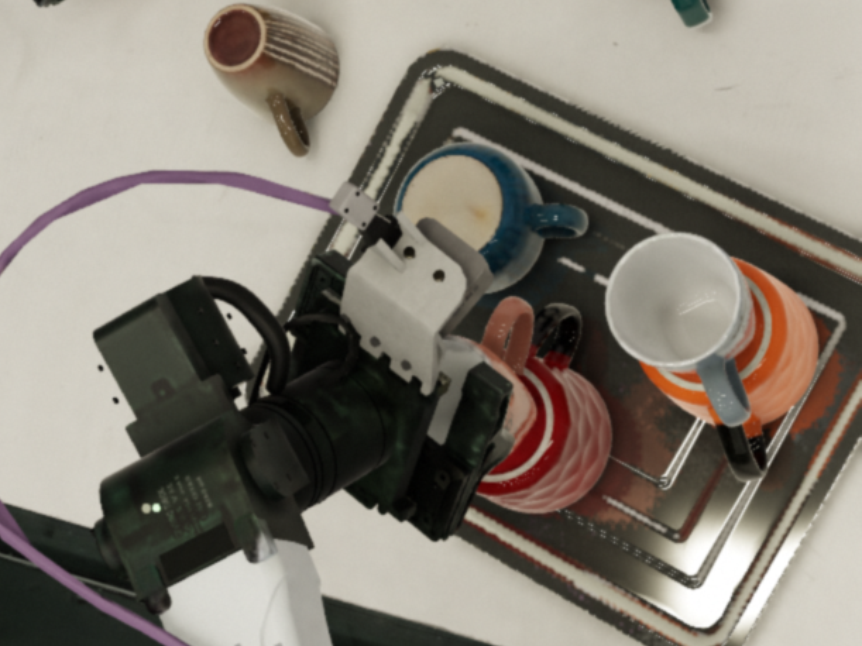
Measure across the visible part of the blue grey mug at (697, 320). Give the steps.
Physical span ≈ 6.3 cm
Endpoints: (662, 369), (737, 267)
Span in pixels = √((737 - 662)² + (369 - 267)²) = 127 px
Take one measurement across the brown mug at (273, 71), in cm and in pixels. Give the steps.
Physical span ≈ 7.0 cm
Endpoints: (242, 104), (317, 26)
Span in pixels = √((317 - 242)² + (104 - 26)²) = 108 px
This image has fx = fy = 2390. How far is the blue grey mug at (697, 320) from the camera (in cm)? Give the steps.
Distance from the camera = focal length × physical span / span in pixels = 2390 × 6.3 / 127 = 118.6 cm
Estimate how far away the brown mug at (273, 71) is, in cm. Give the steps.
Distance from the camera = focal length × physical span / span in pixels = 2390 × 7.0 / 108 = 154.9 cm
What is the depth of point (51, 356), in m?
1.57
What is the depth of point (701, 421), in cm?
138.1
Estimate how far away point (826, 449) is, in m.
1.34
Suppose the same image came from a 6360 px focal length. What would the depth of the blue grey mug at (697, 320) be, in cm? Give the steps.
Distance from the camera = focal length × physical span / span in pixels = 6360 × 6.3 / 127 = 315.5 cm
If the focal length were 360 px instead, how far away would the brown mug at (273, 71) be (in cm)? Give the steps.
Distance from the camera = focal length × physical span / span in pixels = 360 × 7.0 / 108 = 23.3 cm
